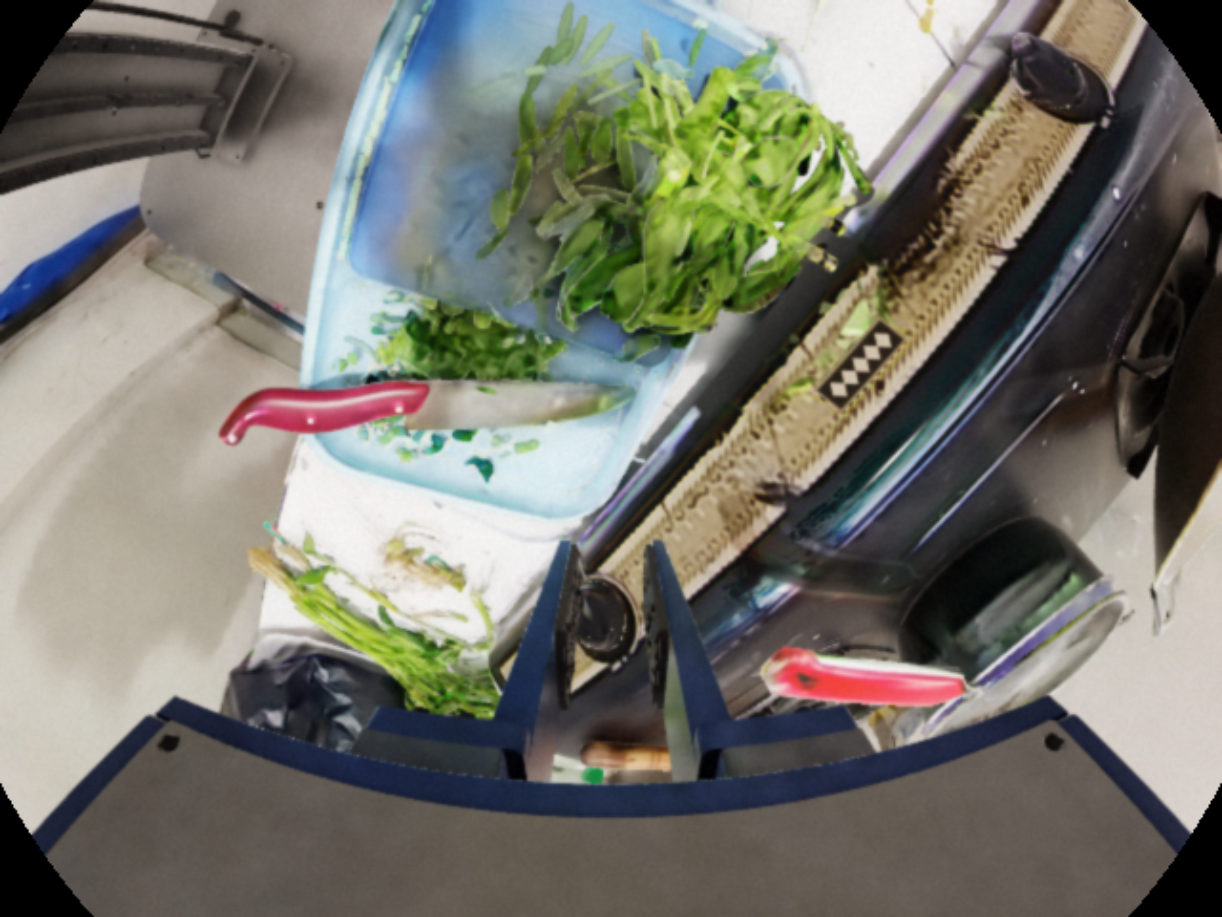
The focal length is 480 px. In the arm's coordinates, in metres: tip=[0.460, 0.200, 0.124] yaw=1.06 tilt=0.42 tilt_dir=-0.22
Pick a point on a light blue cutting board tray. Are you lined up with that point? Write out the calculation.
Light blue cutting board tray: at (560, 461)
Where the gripper would land: (579, 387)
Gap right in the picture ≈ -0.014 m
Gap up in the picture ≈ -0.055 m
Picture right, in the arm's axes = (cos(yaw), sin(yaw)) = (cos(1.06), sin(1.06)) = (0.489, 0.872)
Picture up, in the arm's axes = (-sin(yaw), cos(yaw)) = (-0.872, 0.489)
Move = gap right × picture right + gap up × picture up = -0.014 × (0.489, 0.872) + (-0.055) × (-0.872, 0.489) = (0.041, -0.039) m
New position = tip + move = (0.460, 0.200) + (0.041, -0.039) = (0.501, 0.161) m
Distance to move = √(0.041² + (-0.039)²) = 0.057 m
Lined up (within 0.02 m)? 0.057 ≥ 0.02, so no
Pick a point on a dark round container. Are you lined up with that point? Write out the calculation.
Dark round container: at (980, 585)
Where the gripper would land: (579, 387)
Gap right in the picture ≈ 0.201 m
Gap up in the picture ≈ -0.050 m
Picture right, in the arm's axes = (cos(yaw), sin(yaw)) = (cos(1.06), sin(1.06)) = (0.489, 0.872)
Picture up, in the arm's axes = (-sin(yaw), cos(yaw)) = (-0.872, 0.489)
Move = gap right × picture right + gap up × picture up = 0.201 × (0.489, 0.872) + (-0.050) × (-0.872, 0.489) = (0.142, 0.151) m
New position = tip + move = (0.460, 0.200) + (0.142, 0.151) = (0.602, 0.351) m
Distance to move = √(0.142² + 0.151²) = 0.207 m
Lined up (within 0.02 m)? 0.207 ≥ 0.02, so no
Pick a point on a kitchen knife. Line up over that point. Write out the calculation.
Kitchen knife: at (337, 415)
Where the gripper would land: (579, 387)
Gap right in the picture ≈ -0.132 m
Gap up in the picture ≈ 0.009 m, after correcting for the viewing angle (in raw pixels, the point is below the landing spot)
Picture right, in the arm's axes = (cos(yaw), sin(yaw)) = (cos(1.06), sin(1.06)) = (0.489, 0.872)
Picture up, in the arm's axes = (-sin(yaw), cos(yaw)) = (-0.872, 0.489)
Move = gap right × picture right + gap up × picture up = -0.132 × (0.489, 0.872) + 0.009 × (-0.872, 0.489) = (-0.072, -0.111) m
New position = tip + move = (0.460, 0.200) + (-0.072, -0.111) = (0.388, 0.089) m
Distance to move = √((-0.072)² + (-0.111)²) = 0.132 m
Lined up before moving (within 0.02 m)? 0.132 ≥ 0.02, so no
